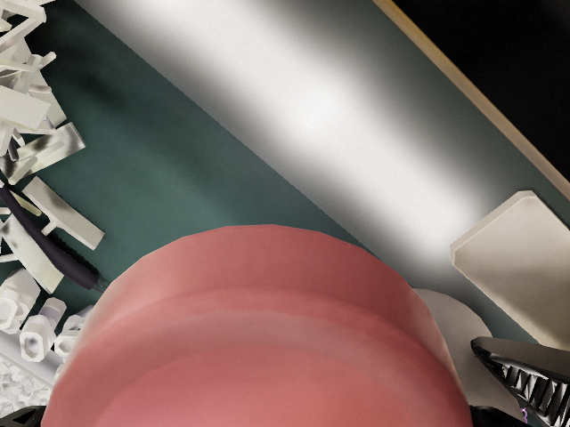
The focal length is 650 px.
farther from lens, the spot at (289, 248) or the white plastic component at (47, 325): white plastic component at (47, 325)
the spot at (289, 248) / the white plastic component at (47, 325) distance (mm): 180
nearest pick (the spot at (380, 364), the spot at (547, 165)): spot at (380, 364)
camera depth of the spot at (142, 201) (mm): 255
depth reading for the spot at (168, 116) (mm): 240
true distance the spot at (142, 201) to the spot at (168, 116) (mm): 37
